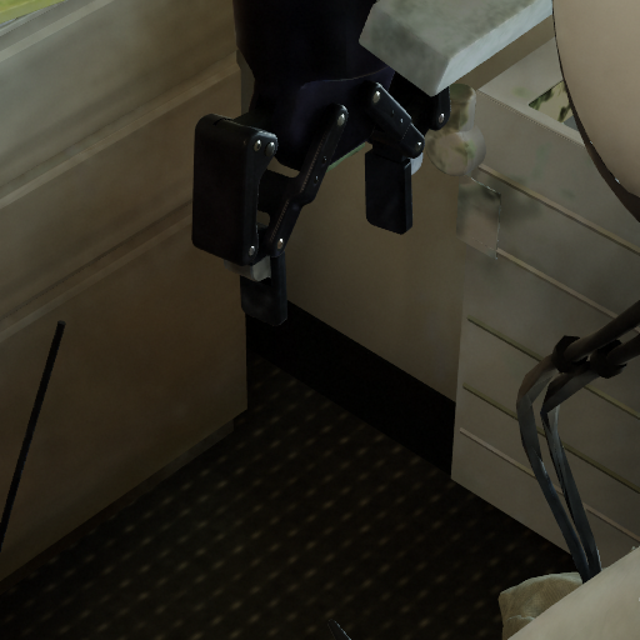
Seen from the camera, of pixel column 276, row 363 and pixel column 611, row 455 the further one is pixel column 276, row 363.
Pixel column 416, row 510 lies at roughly 2.31 m from the camera.
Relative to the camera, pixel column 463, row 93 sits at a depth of 1.85 m.
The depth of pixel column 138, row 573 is 2.24 m.
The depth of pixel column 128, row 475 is 2.24 m.
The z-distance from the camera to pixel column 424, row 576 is 2.24 m.
